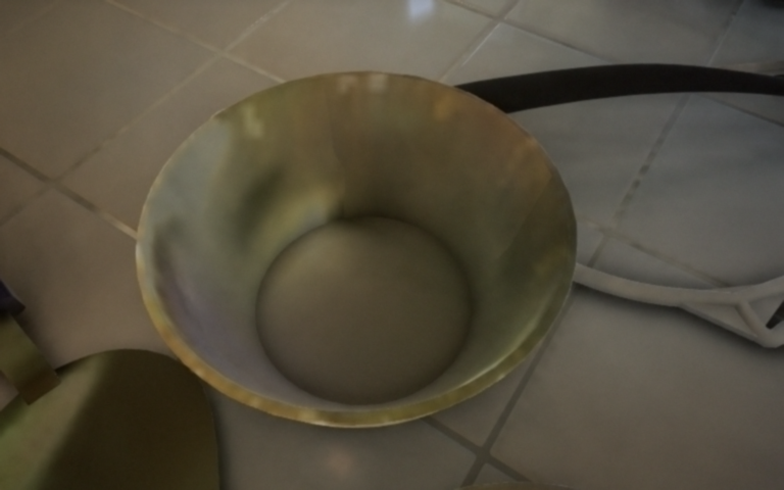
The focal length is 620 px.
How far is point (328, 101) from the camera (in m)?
0.240
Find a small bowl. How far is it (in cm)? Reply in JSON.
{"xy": [283, 197], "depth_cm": 25.1}
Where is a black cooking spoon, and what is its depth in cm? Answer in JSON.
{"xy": [706, 79], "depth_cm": 27.2}
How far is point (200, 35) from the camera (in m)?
0.348
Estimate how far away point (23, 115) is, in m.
0.309
